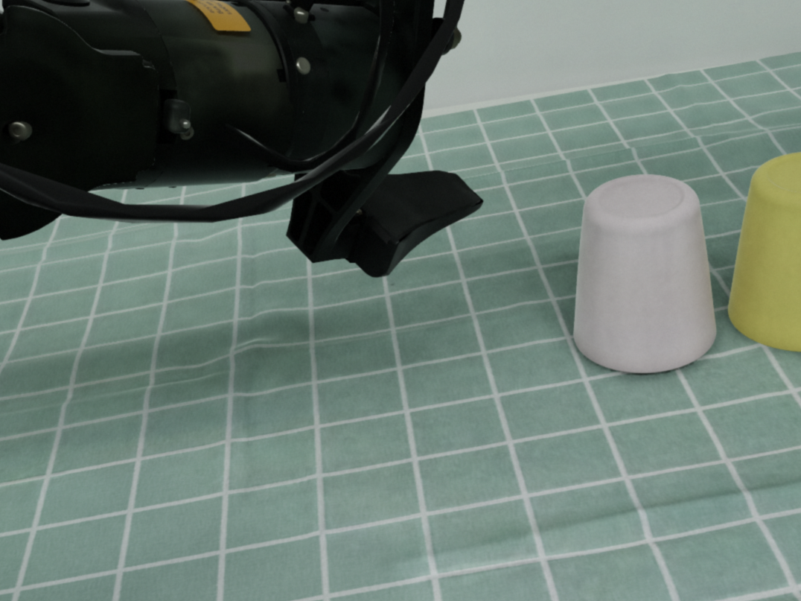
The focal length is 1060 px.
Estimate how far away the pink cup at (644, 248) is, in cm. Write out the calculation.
Actual size ≈ 10.2 cm
Edges: (644, 174), (644, 373)
Size in the image = 373 - 174 = 199 px
Distance from the camera = focal length × actual size / size in the image = 1060 × 10.2 / 199 = 54.3 cm
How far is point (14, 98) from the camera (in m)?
0.265
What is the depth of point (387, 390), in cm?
56.8
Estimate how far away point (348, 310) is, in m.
0.639
